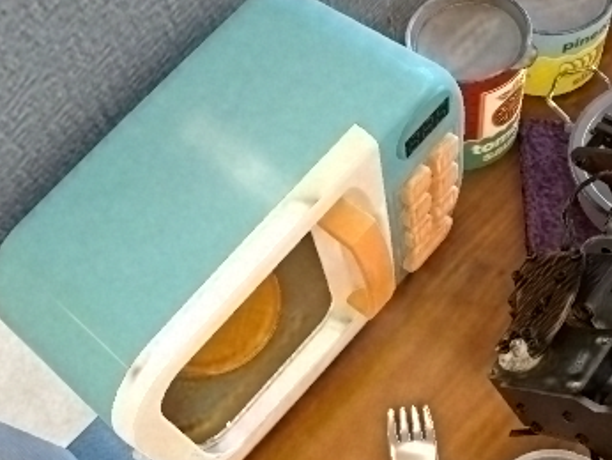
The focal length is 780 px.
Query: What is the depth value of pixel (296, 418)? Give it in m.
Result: 0.429
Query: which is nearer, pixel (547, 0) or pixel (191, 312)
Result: pixel (191, 312)
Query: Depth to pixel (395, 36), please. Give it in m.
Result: 0.543
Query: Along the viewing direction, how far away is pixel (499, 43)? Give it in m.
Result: 0.437
